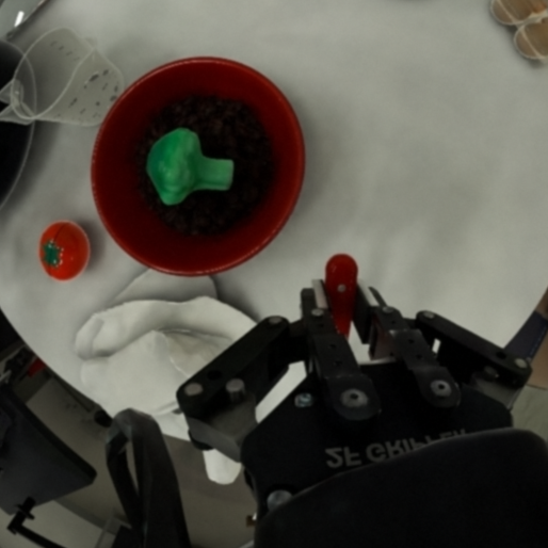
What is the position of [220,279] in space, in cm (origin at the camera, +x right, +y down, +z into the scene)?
(-4.9, 0.5, 26.4)

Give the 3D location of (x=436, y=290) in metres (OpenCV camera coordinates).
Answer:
(0.163, 0.017, 0.261)

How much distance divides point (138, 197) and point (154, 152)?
0.223 ft

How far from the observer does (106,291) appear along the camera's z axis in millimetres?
271

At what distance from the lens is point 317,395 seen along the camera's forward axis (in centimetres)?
8.2

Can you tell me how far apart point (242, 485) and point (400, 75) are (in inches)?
73.03

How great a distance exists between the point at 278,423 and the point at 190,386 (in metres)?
0.029

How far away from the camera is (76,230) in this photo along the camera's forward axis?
227 mm

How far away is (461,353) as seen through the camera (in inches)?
3.78

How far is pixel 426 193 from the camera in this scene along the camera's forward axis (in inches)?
9.36

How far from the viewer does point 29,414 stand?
29.0 centimetres

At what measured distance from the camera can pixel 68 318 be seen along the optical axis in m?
0.282

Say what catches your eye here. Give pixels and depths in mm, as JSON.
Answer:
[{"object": "green toy broccoli", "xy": [170, 161], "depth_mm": 165}, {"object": "red bowl", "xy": [112, 158], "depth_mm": 197}, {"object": "clear plastic measuring cup", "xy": [48, 75], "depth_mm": 168}]

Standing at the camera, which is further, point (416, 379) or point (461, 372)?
point (461, 372)

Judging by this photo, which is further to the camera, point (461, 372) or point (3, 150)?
point (3, 150)

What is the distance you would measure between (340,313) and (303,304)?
26 millimetres

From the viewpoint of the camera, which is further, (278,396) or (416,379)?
(278,396)

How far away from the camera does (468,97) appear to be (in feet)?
0.685
